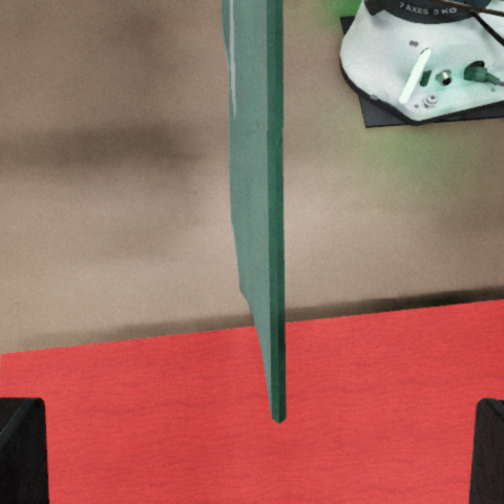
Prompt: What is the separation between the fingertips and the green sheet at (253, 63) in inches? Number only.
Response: 6.7

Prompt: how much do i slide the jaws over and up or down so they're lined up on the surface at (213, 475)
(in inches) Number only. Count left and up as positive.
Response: (0.6, -8.4)

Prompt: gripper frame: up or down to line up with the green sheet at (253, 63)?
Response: up

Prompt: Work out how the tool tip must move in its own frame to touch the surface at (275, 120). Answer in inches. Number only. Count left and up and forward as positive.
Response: (-0.3, 2.1, 2.8)

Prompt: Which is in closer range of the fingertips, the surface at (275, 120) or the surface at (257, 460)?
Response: surface at (275, 120)

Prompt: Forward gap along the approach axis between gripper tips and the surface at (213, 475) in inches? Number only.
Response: 15.4

